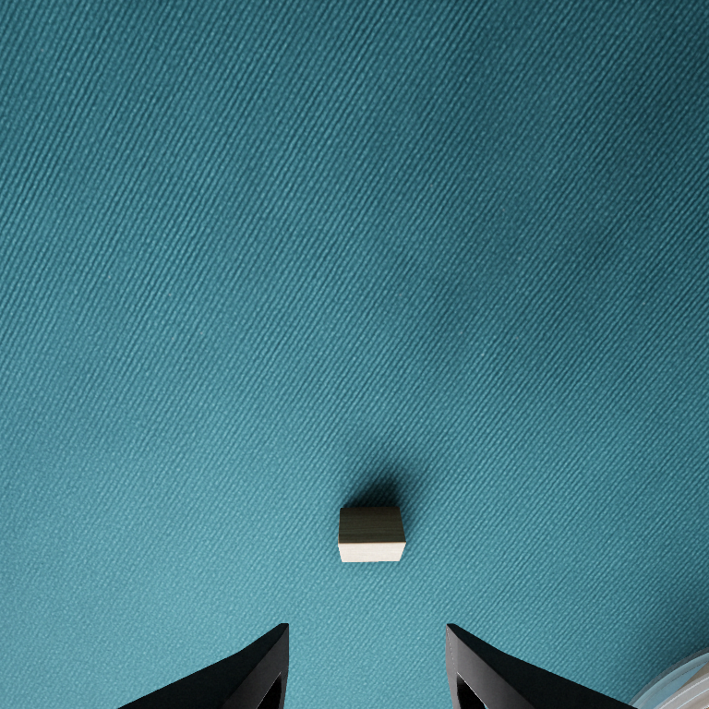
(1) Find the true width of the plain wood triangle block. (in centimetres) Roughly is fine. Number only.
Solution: 3
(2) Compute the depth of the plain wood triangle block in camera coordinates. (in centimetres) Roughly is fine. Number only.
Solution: 18
